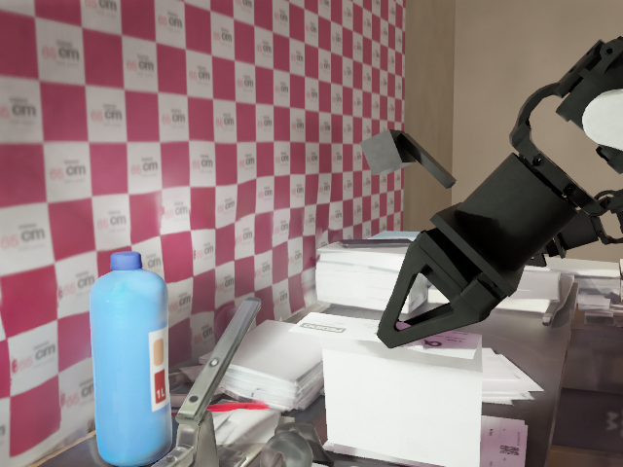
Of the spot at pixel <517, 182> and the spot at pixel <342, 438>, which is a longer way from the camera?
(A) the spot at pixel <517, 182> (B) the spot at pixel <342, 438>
B
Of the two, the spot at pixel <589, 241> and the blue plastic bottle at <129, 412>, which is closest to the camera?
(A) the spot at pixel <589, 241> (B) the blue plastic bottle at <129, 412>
B
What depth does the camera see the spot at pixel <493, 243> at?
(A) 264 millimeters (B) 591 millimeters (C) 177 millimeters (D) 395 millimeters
D
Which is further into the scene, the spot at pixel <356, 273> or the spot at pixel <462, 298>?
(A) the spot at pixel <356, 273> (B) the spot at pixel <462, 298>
A
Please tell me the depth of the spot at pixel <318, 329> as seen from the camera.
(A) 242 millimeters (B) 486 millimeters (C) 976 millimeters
B
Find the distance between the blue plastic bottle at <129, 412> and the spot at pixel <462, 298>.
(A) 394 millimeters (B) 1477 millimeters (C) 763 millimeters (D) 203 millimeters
A
